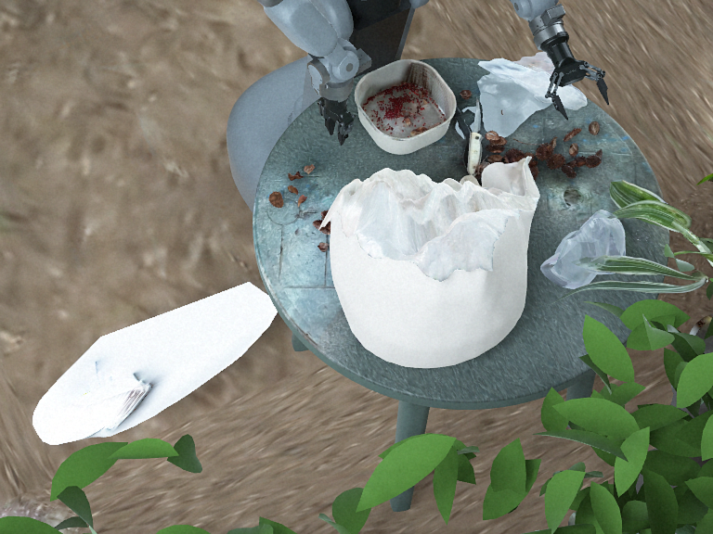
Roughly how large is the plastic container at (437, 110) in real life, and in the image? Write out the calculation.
Real span ≈ 21.6 cm
Opposite edges: (363, 126), (447, 84)
Span in the image = sqrt((447 - 363)^2 + (126 - 84)^2) = 94 px
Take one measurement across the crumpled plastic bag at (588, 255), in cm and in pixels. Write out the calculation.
Real span ≈ 19.1 cm
Opposite edges: (559, 285), (621, 223)
Span in the image = sqrt((621 - 559)^2 + (285 - 223)^2) = 88 px
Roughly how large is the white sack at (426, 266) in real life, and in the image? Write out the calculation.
Real span ≈ 41.6 cm
Opposite edges: (332, 274), (527, 258)
Span in the image = sqrt((527 - 332)^2 + (274 - 258)^2) = 196 px
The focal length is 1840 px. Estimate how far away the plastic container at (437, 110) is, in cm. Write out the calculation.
Distance from the camera = focal length * real span / span in the image = 1840 * 21.6 / 94 = 422.8 cm
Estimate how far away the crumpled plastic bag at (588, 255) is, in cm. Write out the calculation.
Distance from the camera = focal length * real span / span in the image = 1840 * 19.1 / 88 = 399.4 cm
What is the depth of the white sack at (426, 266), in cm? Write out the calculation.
Distance from the camera = focal length * real span / span in the image = 1840 * 41.6 / 196 = 390.5 cm
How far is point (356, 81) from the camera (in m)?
4.351
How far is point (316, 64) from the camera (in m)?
3.858
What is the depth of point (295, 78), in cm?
498.4
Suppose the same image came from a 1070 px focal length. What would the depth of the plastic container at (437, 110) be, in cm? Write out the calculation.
Distance from the camera = focal length * real span / span in the image = 1070 * 21.6 / 94 = 245.9 cm
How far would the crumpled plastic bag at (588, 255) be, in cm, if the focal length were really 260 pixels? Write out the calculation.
Distance from the camera = focal length * real span / span in the image = 260 * 19.1 / 88 = 56.4 cm
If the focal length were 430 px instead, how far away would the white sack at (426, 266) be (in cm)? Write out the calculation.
Distance from the camera = focal length * real span / span in the image = 430 * 41.6 / 196 = 91.3 cm
